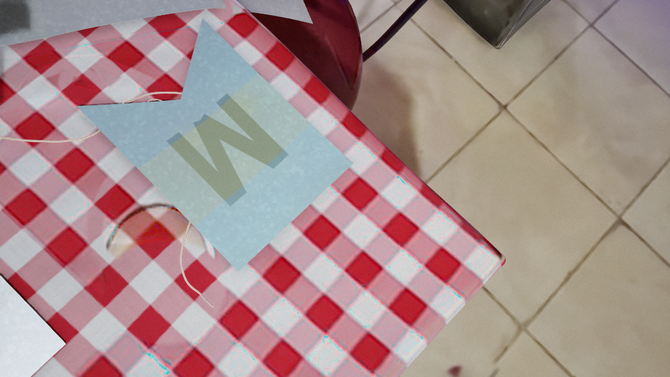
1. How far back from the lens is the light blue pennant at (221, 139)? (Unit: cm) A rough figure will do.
46 cm
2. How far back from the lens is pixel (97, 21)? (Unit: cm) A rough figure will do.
48 cm
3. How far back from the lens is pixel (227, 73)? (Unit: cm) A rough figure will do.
48 cm
